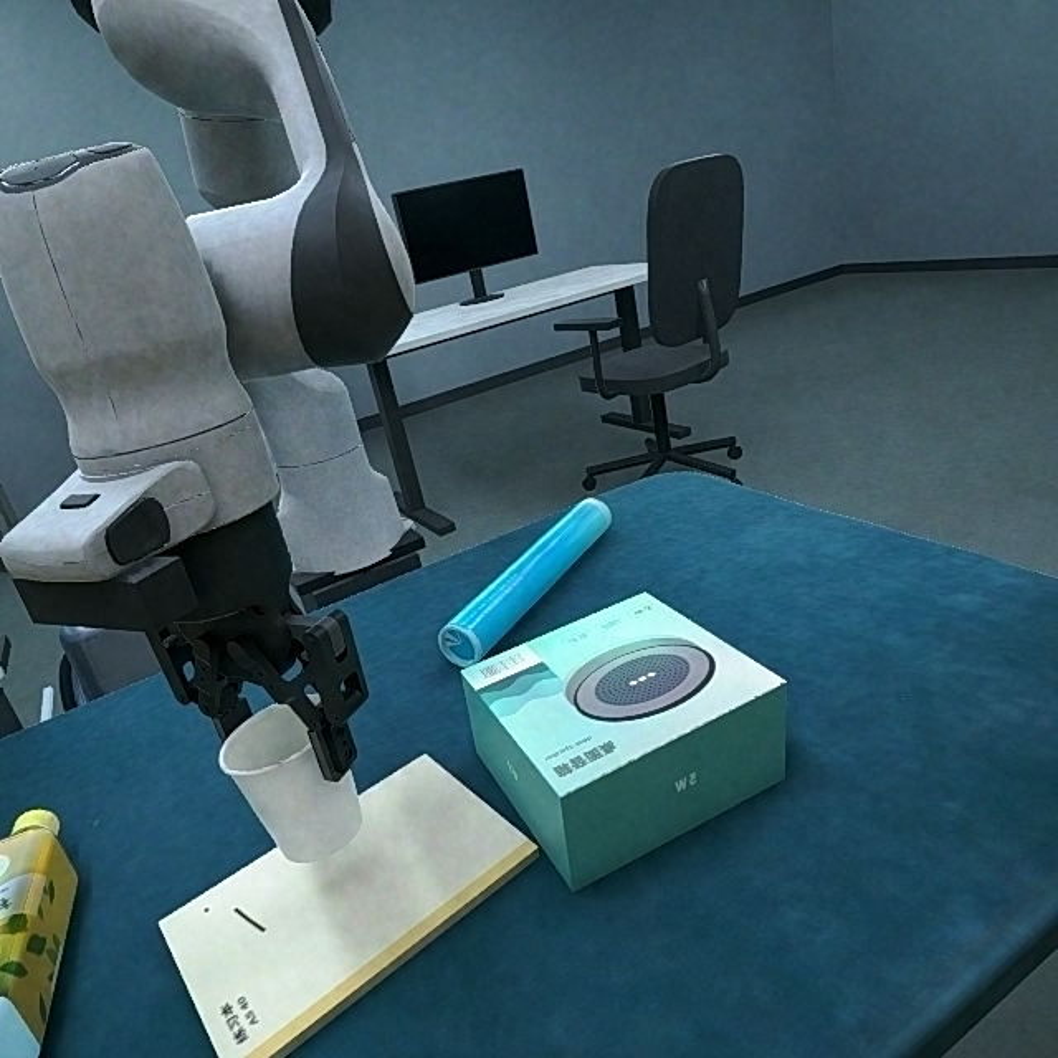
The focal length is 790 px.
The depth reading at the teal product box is 47.2 cm.
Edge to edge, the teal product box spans 19.1 cm.
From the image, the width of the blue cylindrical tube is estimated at 4.3 cm.
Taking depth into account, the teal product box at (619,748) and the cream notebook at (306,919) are 22.3 cm apart.
